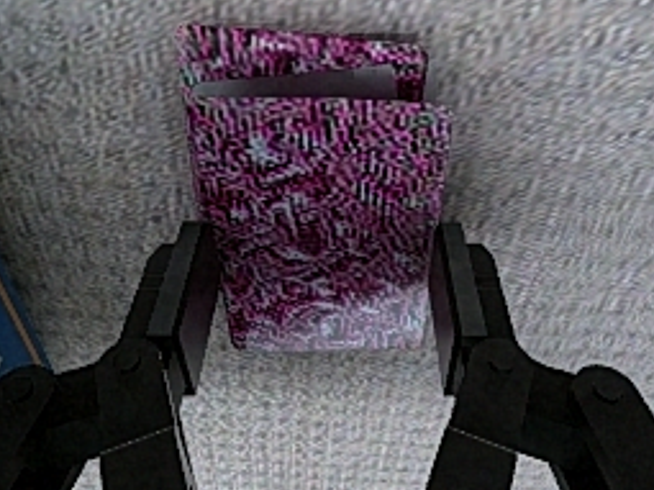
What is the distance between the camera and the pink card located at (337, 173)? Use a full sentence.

The range from the camera to the pink card located at (337, 173) is 13.7 cm.

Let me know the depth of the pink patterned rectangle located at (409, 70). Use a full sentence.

Relative to the camera, the pink patterned rectangle located at (409, 70) sits at a depth of 13.2 cm.

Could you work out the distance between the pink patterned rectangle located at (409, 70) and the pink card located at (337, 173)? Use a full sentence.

The actual distance between the pink patterned rectangle located at (409, 70) and the pink card located at (337, 173) is close to 2.9 cm.

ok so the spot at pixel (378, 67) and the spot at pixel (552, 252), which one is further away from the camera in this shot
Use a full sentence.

Of the spot at pixel (378, 67) and the spot at pixel (552, 252), the one sitting further away is the spot at pixel (552, 252).

